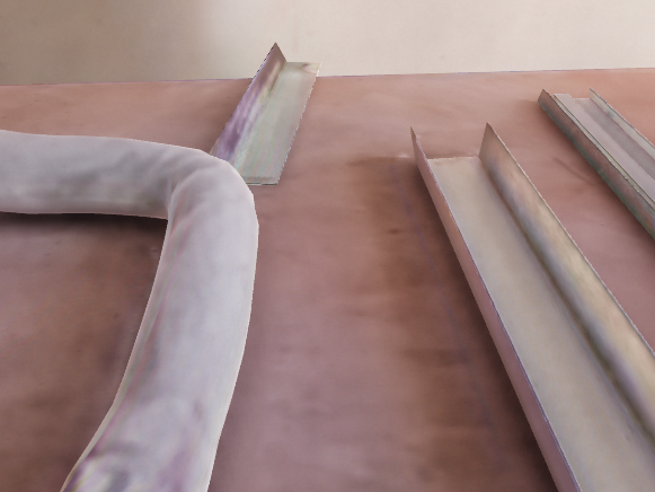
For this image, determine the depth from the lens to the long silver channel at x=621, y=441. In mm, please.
190 millimeters
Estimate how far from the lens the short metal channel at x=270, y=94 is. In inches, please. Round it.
18 inches
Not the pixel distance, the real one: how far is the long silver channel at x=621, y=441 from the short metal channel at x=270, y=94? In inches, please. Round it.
14 inches
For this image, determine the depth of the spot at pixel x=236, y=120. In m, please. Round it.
0.39 meters
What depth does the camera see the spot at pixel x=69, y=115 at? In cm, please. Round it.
43 centimeters
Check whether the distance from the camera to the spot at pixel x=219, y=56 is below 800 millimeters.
No
